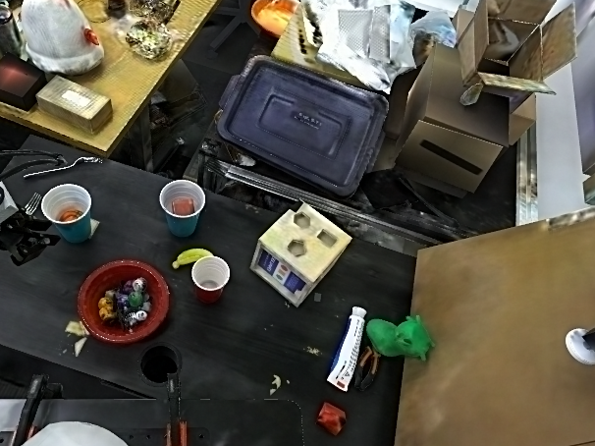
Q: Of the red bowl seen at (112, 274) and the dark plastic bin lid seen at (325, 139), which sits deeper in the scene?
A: Out of the red bowl seen at (112, 274) and the dark plastic bin lid seen at (325, 139), the one further from the camera is the dark plastic bin lid.
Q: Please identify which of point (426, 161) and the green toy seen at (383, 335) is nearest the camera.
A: Between point (426, 161) and the green toy seen at (383, 335), the one closer to the camera is the green toy seen at (383, 335).
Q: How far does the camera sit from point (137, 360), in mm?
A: The camera is separated from point (137, 360) by 853 millimetres.
